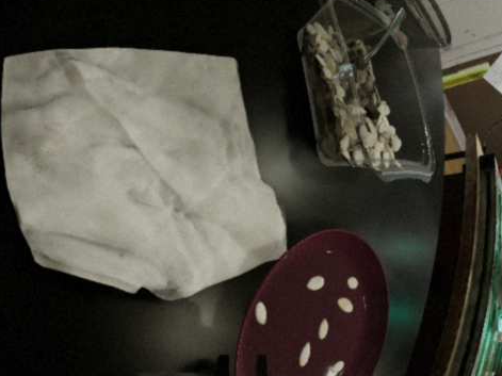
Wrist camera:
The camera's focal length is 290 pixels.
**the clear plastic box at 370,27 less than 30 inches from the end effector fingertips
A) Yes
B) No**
A

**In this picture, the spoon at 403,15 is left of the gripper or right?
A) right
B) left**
A

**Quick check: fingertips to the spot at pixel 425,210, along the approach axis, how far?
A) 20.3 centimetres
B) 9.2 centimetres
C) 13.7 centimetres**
A

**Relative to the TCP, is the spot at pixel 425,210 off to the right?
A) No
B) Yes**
B

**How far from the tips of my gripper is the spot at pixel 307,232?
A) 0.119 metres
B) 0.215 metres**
A

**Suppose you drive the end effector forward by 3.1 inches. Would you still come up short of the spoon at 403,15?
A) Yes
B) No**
B

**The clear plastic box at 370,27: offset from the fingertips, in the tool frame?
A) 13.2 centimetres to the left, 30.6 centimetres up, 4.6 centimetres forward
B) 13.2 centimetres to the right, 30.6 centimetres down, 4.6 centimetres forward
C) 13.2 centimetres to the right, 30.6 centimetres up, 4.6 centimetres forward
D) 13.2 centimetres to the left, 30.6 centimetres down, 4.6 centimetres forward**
C

